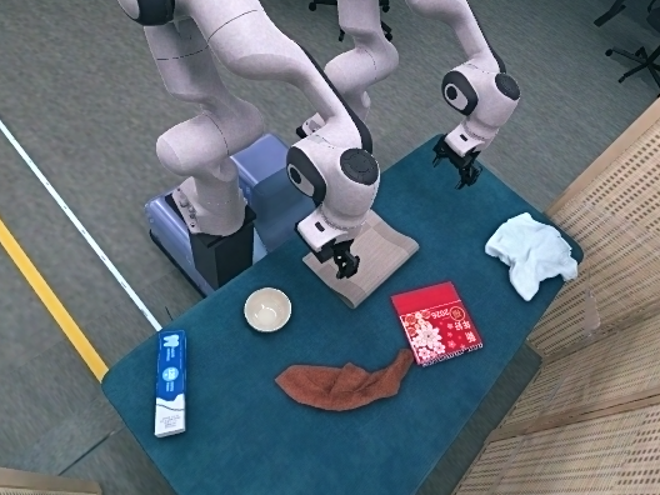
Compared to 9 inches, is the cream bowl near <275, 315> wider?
no
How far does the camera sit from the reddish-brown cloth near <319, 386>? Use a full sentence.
Looking through the camera, the reddish-brown cloth near <319, 386> is about 43.2 inches away.
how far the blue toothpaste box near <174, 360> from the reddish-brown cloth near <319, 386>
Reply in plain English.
Straight-line distance, the blue toothpaste box near <174, 360> to the reddish-brown cloth near <319, 386>: 13.8 inches.
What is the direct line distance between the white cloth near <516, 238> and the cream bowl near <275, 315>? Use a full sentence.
The estimated distance from the cream bowl near <275, 315> to the white cloth near <516, 238> is 33.3 inches.
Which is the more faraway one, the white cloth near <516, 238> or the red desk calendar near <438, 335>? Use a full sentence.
Of the white cloth near <516, 238> and the red desk calendar near <438, 335>, the one with the larger depth is the white cloth.
